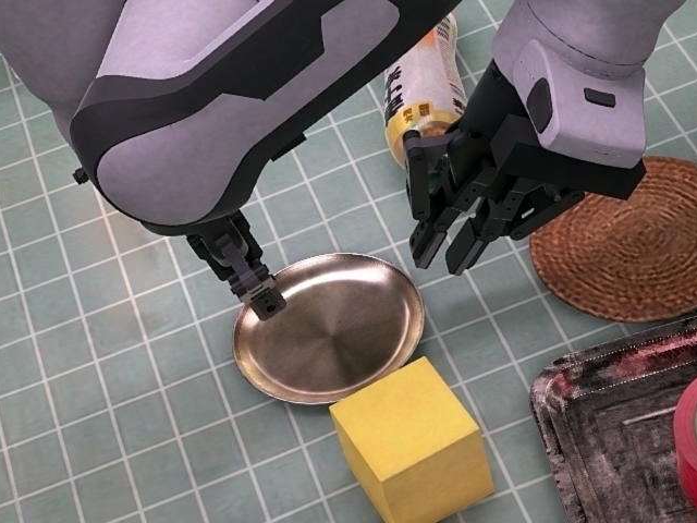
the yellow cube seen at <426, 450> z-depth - 108.4 cm.
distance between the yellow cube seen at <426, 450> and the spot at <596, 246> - 24.8 cm.
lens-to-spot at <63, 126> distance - 104.7 cm.
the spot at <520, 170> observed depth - 105.5 cm.
